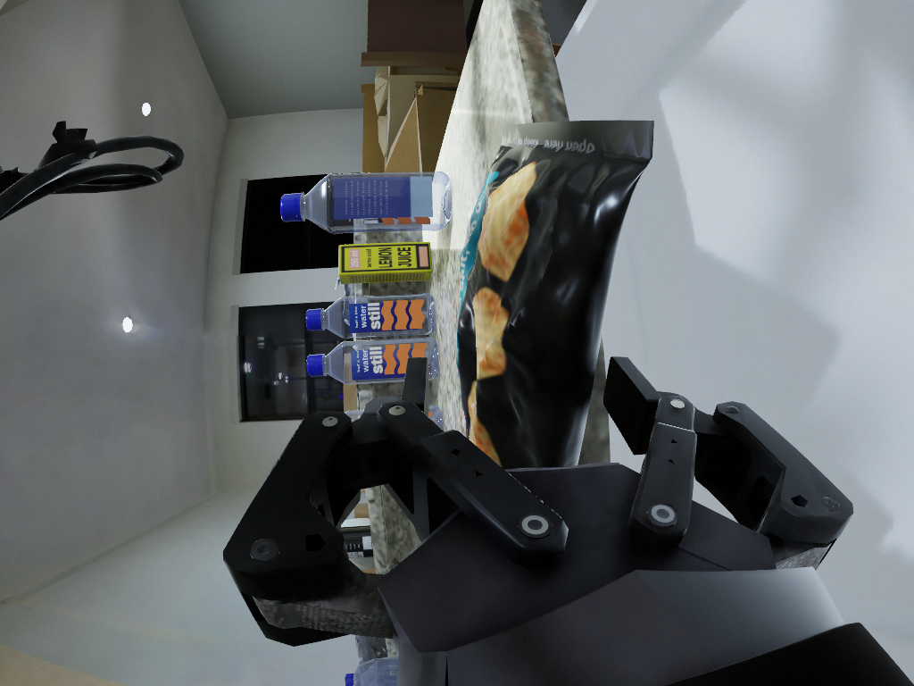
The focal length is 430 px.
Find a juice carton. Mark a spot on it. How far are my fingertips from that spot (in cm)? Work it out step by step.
Where the fingertips would meet: at (517, 372), depth ~ 17.3 cm
Juice carton: at (398, 266), depth ~ 61.1 cm
Forward = object depth - fingertip depth = 61.1 - 17.3 = 43.8 cm
Right of the fingertips ~ -10.9 cm
Down from the fingertips ~ -12.2 cm
Distance = sqrt(forward**2 + right**2 + down**2) = sqrt(43.8**2 + (-10.9)**2 + (-12.2)**2) = 46.8 cm
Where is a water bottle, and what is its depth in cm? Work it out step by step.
Position in the image: (369, 366)
Edges: (307, 365), (438, 358)
Span in the image = sqrt((438 - 307)**2 + (365 - 358)**2) = 131 px
True span ~ 18.4 cm
Distance = focal length * true span / span in the image = 430 * 18.4 / 131 = 60.4 cm
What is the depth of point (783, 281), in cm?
19.1
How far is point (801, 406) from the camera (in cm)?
18.1
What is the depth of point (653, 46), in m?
0.239
